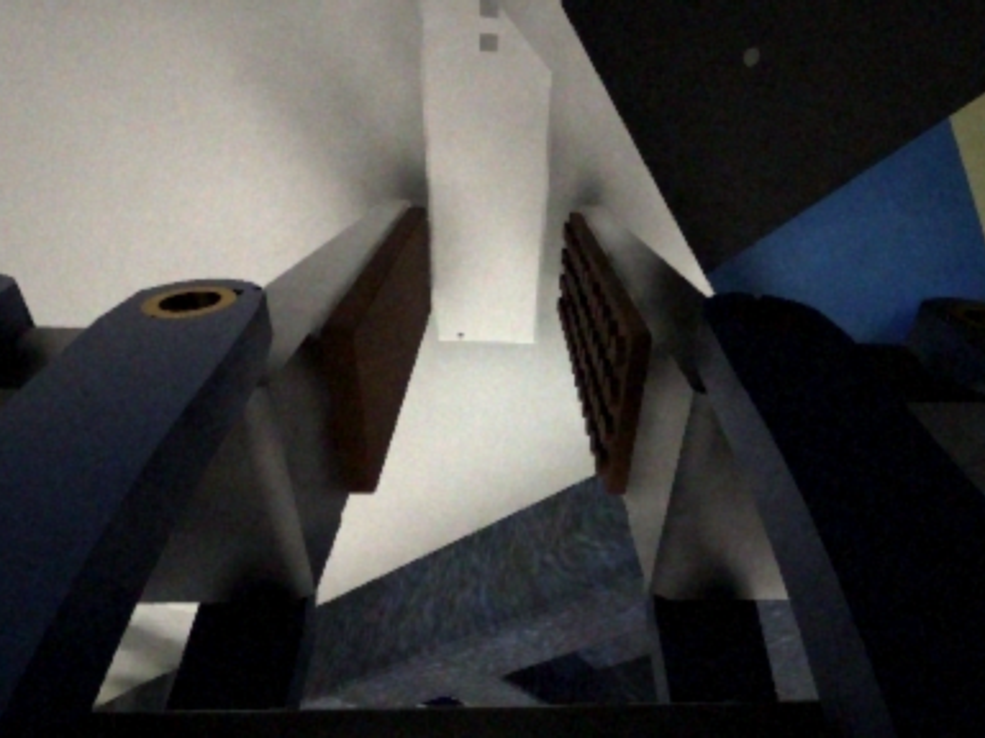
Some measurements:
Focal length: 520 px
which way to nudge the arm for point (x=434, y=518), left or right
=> left
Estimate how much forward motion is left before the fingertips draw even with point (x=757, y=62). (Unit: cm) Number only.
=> 36.8
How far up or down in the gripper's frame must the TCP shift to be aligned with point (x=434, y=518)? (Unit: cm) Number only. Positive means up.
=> -8.3
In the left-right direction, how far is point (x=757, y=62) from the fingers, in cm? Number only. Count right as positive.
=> 20.0
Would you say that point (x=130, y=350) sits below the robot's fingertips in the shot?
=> yes
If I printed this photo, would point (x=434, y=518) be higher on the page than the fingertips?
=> no
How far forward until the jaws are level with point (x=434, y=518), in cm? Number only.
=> 1.9
